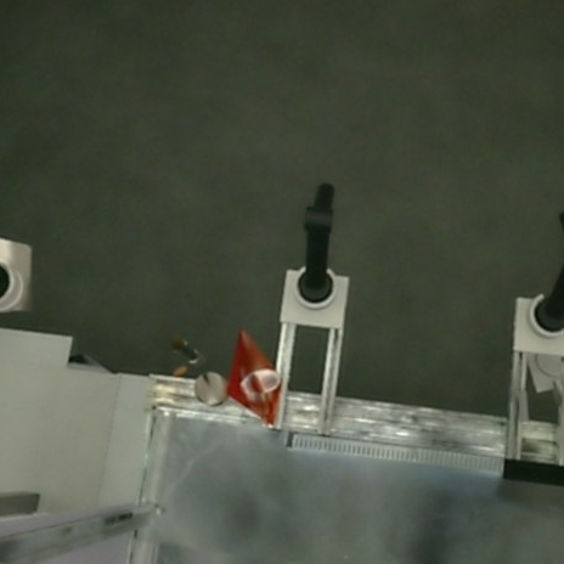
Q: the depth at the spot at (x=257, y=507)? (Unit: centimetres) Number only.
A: 164
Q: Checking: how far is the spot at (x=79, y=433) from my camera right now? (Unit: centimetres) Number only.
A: 171
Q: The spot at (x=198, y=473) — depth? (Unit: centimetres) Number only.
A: 167
